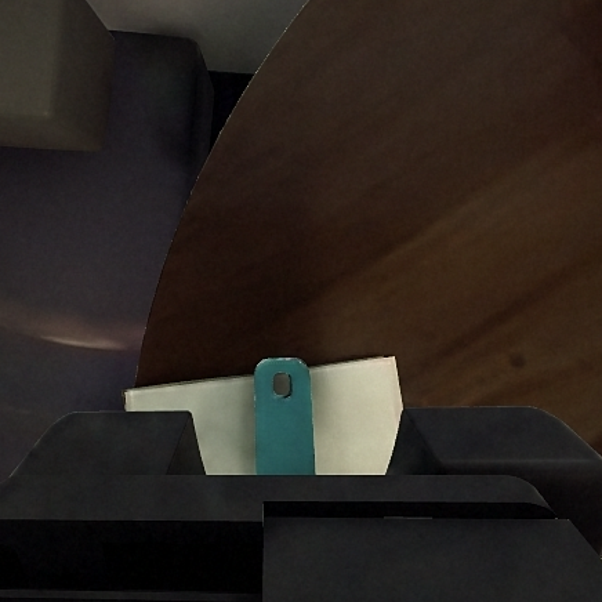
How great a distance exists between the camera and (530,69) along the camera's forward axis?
15.8cm

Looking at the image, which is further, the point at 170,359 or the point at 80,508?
the point at 170,359

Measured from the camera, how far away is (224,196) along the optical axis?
0.493 ft

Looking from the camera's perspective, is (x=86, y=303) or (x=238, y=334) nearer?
(x=238, y=334)

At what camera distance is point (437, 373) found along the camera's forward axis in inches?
6.89

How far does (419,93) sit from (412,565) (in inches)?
6.72

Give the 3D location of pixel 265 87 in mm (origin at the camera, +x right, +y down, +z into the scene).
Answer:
(-18, -97, 145)

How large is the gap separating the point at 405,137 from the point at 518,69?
5.6 centimetres

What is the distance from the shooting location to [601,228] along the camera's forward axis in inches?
6.83

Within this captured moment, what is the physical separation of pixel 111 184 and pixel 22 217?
0.225 metres

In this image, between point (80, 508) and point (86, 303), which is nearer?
point (80, 508)

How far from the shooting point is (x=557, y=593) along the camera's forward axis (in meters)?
0.035

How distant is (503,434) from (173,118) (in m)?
0.900

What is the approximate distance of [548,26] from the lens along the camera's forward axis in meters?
0.156

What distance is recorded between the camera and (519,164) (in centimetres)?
16.5

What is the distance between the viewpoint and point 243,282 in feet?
0.517

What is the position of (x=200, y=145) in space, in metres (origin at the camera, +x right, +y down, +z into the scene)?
(-0.286, -0.434, 0.874)
